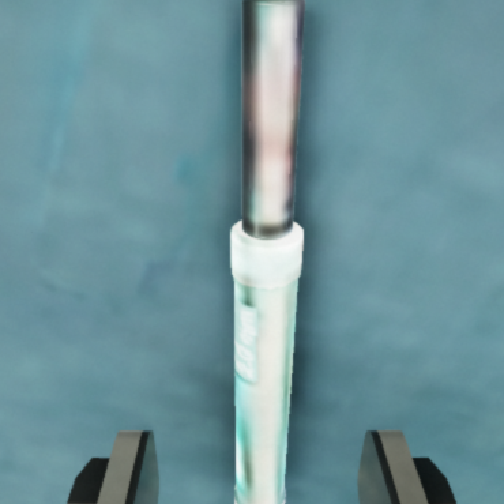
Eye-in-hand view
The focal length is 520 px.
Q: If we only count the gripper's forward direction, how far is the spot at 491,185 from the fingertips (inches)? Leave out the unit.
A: 1.5
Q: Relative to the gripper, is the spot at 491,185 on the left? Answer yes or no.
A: no
